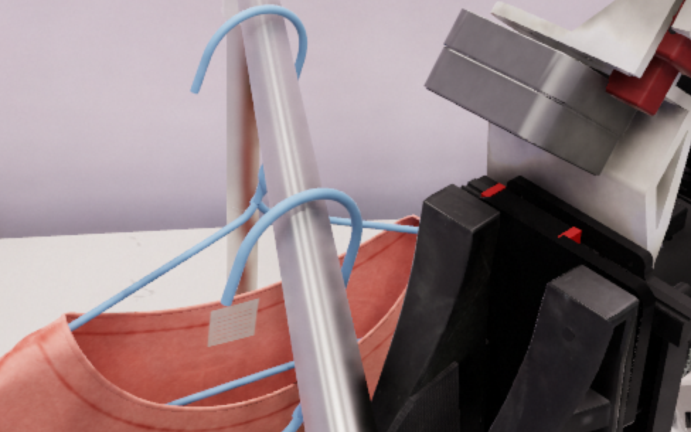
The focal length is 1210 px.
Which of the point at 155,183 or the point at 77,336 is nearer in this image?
the point at 77,336

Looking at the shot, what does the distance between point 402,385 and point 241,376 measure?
12.93 inches

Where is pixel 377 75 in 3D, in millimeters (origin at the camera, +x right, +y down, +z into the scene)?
(33, -144, 1245)

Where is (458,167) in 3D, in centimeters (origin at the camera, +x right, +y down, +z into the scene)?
(12.4, -5.3, 133.2)

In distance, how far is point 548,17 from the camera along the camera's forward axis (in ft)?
4.06

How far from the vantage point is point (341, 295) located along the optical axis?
36.5 centimetres

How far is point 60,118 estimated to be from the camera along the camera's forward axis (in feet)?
3.98

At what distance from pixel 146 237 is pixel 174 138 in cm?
10.6

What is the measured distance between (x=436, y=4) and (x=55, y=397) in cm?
74.6

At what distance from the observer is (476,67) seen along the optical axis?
306 millimetres

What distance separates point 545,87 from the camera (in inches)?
11.50

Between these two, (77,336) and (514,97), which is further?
(77,336)

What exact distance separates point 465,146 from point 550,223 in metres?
0.98

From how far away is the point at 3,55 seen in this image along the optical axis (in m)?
1.16

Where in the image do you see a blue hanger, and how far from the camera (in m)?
(228, 292), 0.398 m

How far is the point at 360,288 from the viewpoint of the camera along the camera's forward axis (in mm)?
678

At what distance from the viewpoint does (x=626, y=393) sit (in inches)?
12.98

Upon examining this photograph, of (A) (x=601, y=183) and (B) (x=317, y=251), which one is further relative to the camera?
(B) (x=317, y=251)
